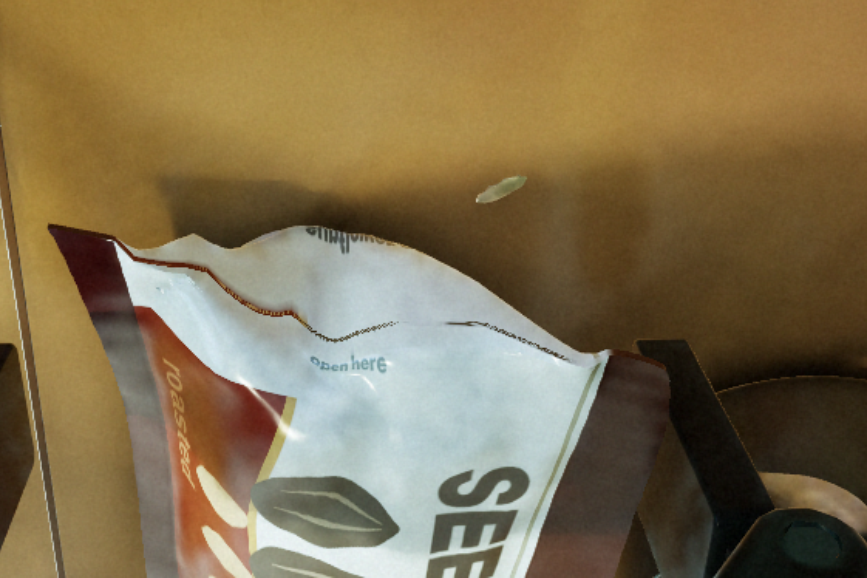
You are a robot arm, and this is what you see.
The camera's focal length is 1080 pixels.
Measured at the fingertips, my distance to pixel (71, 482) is 0.061m.
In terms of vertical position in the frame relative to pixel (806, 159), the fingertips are further down.
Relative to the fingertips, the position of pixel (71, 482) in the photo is lower.
